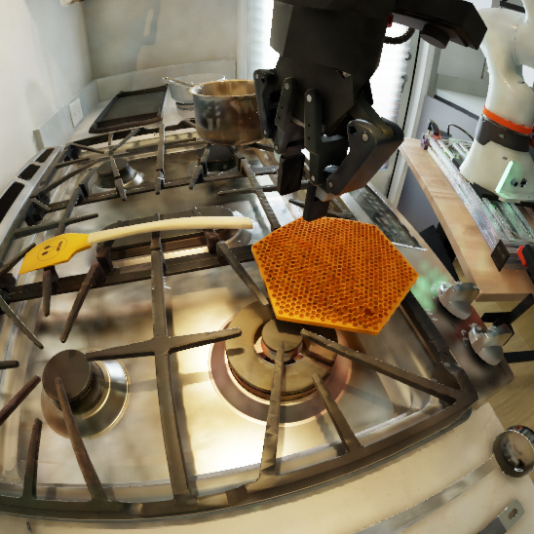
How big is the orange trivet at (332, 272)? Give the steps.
Real size ≈ 17.4 cm
Edges: (255, 260), (413, 285)
Size in the image = √((413 − 255)² + (285 − 260)²) = 160 px
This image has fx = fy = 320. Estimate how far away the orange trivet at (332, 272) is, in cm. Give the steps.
Distance from the camera = focal length × real size / size in the image = 320 × 17.4 / 160 = 34.8 cm
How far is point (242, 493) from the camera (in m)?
0.18
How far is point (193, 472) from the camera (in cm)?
24.1
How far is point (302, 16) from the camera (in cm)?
13.3
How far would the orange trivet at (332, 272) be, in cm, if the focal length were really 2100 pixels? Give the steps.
Distance from the camera = focal length × real size / size in the image = 2100 × 17.4 / 160 = 228.4 cm
